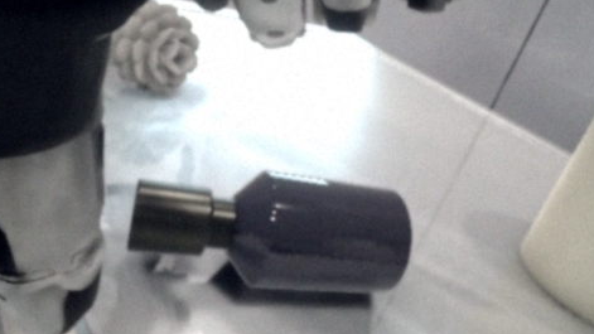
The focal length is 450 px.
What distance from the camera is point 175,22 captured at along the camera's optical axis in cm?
27.6

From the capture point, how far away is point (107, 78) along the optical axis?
292mm

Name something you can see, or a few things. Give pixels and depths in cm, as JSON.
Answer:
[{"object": "dark bottle", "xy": [357, 238], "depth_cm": 15.6}]

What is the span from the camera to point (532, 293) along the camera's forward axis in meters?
0.22

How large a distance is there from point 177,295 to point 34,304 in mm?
93

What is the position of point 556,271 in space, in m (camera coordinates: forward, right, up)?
(0.220, 0.131, -0.053)

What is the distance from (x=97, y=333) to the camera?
13.5cm

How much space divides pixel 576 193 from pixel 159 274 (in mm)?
194

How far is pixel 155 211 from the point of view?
5.67 inches

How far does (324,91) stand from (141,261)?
278mm

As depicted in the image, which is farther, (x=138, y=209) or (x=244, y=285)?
(x=244, y=285)

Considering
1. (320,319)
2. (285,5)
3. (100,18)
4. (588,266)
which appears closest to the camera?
(100,18)

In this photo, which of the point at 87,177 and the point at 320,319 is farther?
the point at 320,319

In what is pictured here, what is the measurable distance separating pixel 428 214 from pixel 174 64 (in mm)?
175

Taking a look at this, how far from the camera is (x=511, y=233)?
0.889ft

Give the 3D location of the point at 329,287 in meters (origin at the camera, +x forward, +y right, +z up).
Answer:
(0.164, 0.012, -0.044)

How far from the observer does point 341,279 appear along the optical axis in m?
0.16

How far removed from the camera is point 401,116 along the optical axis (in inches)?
16.36
